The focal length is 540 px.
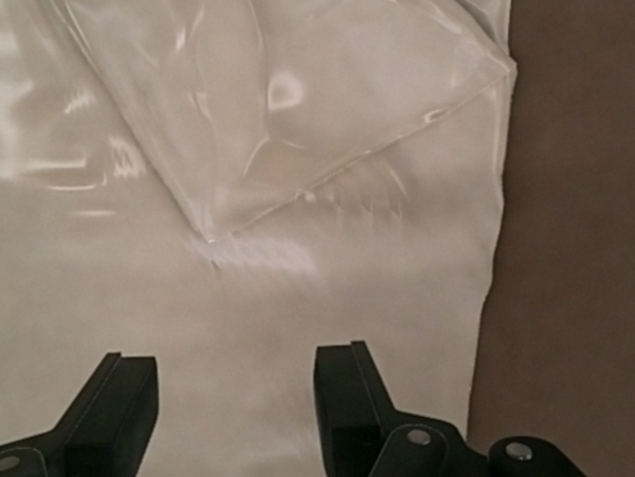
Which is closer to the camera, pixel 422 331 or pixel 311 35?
pixel 311 35

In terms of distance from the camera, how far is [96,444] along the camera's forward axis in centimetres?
12.0

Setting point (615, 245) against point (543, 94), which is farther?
point (615, 245)

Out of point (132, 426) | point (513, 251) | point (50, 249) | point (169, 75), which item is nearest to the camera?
point (132, 426)

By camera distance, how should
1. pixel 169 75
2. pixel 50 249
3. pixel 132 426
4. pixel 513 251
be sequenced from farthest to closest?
pixel 513 251, pixel 50 249, pixel 169 75, pixel 132 426

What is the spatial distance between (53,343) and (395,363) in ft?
0.76

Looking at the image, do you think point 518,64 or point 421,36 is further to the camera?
point 518,64

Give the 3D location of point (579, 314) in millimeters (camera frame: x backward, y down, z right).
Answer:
(-389, 53, 184)

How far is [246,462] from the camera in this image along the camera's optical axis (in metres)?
0.39

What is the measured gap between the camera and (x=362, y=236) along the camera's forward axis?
0.35 meters

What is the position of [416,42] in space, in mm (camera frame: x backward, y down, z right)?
(-306, -113, 57)

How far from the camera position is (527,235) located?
371 millimetres

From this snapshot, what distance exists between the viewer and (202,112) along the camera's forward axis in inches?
11.95

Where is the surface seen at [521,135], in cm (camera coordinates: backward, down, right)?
(-35.4, -6.8, 13.4)

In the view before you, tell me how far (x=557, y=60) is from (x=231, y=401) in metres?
0.31

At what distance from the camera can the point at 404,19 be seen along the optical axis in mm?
300

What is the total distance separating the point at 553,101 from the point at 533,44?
40mm

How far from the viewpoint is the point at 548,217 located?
369mm

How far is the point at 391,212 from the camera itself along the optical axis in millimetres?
344

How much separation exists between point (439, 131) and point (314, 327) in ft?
0.50

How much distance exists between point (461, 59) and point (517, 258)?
14.4 cm

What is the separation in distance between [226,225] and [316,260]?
2.48 inches

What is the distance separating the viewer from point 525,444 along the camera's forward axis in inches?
4.35
